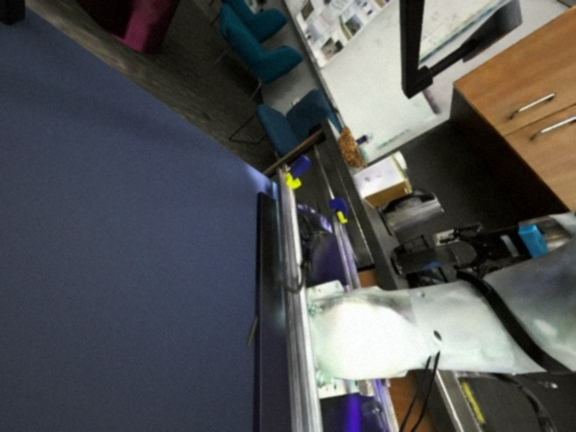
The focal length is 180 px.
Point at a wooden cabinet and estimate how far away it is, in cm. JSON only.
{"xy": [531, 66], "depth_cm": 67.1}
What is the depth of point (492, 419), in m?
0.749
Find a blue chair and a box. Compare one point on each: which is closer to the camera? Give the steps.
Blue chair: at (303, 112), depth: about 161.9 cm
Box: at (377, 177), depth: about 67.6 cm
Depths: 67.6 < 161.9
Closer to the camera: box
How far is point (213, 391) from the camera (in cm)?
16.4
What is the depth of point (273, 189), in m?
0.378
